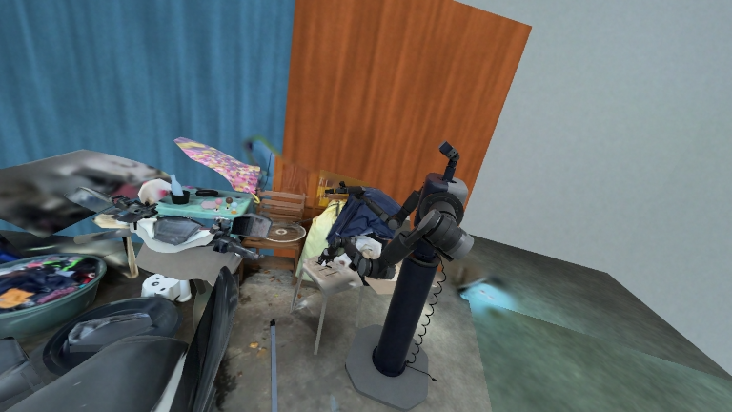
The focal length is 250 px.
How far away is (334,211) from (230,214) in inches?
30.47

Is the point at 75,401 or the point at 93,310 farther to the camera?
the point at 93,310

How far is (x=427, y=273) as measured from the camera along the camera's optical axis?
122.7cm

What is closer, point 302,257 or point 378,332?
point 378,332

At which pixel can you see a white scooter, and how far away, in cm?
(173,254), 97.7 cm

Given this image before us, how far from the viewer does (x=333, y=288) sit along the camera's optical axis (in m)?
1.441

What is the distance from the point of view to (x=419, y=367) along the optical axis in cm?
154.6

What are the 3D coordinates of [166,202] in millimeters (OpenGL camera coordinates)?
(-1322, 22, -1657)

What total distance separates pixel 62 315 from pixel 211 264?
1179mm

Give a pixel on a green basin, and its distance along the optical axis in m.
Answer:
[10,320], 1.217 m

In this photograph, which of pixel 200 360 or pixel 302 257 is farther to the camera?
pixel 302 257

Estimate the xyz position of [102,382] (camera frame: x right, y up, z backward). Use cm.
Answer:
(-64.5, -43.3, -61.3)

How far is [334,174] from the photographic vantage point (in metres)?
2.160

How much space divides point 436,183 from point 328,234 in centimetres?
114.8

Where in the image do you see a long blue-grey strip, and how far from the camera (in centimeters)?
(273, 340), 153.7 centimeters

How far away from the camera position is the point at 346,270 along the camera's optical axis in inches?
64.22

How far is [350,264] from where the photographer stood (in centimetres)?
168.1

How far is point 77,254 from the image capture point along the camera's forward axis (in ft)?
5.350

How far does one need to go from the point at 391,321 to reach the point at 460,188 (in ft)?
2.715

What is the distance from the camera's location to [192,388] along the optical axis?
2.765 feet

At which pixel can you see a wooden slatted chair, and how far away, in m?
[287, 204], 2.146 m

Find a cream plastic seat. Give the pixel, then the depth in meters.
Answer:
(337,283), 1.489 meters
